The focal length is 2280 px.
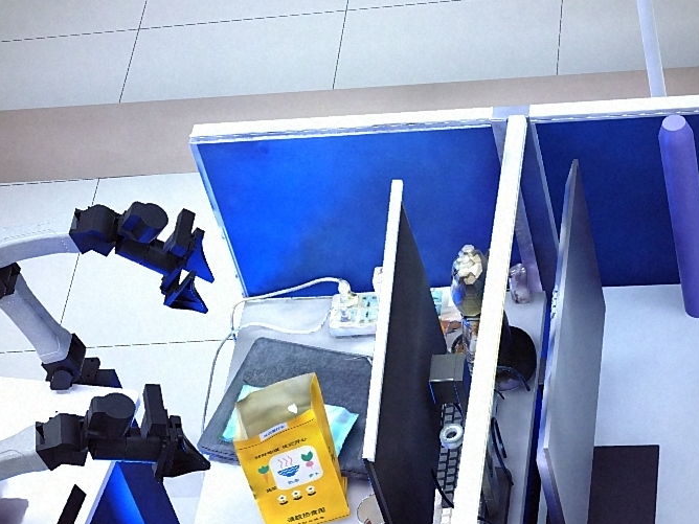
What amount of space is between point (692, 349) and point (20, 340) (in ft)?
6.726

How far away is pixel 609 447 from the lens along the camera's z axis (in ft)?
13.315

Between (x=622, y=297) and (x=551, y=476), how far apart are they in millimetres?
924

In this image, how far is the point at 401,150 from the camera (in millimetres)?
4155

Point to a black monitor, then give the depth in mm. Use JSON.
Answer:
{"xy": [401, 406], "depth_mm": 3645}

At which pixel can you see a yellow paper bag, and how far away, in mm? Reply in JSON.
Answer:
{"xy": [266, 445], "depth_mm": 3919}

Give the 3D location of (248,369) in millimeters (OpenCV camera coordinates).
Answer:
(-193, 206, 4347)

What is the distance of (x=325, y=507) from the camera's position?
405.5cm

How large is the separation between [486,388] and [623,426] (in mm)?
557

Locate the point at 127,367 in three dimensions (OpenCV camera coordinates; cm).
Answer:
(-53.7, 25.5, 550.1)

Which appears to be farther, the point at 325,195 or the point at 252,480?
the point at 325,195

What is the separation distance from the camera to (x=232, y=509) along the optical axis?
163.39 inches

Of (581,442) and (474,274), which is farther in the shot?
(474,274)

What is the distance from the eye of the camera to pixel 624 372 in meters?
4.184

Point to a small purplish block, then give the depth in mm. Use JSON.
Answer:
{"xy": [521, 279], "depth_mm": 4317}

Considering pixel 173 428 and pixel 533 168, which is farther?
pixel 533 168

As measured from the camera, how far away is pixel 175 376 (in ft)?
17.873

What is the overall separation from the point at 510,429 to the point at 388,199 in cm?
48.7

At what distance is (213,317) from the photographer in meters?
5.558

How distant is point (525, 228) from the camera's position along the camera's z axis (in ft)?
13.934
